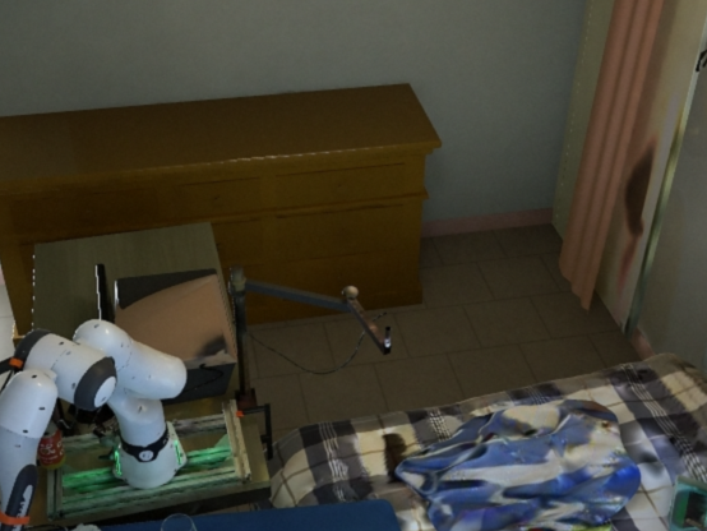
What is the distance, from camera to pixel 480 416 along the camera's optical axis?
2.80m

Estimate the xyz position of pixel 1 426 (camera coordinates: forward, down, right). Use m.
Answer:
(1.848, 0.306, -0.667)

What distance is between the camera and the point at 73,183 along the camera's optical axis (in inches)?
143.04

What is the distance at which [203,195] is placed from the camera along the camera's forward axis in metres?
3.79

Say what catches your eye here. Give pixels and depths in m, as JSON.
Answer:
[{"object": "teal container", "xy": [684, 508], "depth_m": 2.462}]

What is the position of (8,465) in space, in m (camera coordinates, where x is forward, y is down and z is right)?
(1.845, 0.378, -0.654)

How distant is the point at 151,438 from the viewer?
2.37 metres

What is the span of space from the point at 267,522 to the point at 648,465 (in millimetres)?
1062

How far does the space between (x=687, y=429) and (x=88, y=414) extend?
1661mm

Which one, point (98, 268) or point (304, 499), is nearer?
point (304, 499)

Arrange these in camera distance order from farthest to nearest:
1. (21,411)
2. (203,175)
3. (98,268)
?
(203,175) → (98,268) → (21,411)

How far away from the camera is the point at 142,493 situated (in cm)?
243.8

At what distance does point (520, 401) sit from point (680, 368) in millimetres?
510

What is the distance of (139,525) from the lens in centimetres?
229.8

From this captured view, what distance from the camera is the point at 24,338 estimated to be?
196.8 centimetres

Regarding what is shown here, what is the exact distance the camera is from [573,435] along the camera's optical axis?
8.795 ft

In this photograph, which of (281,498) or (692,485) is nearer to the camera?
(692,485)

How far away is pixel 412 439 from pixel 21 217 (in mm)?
1850
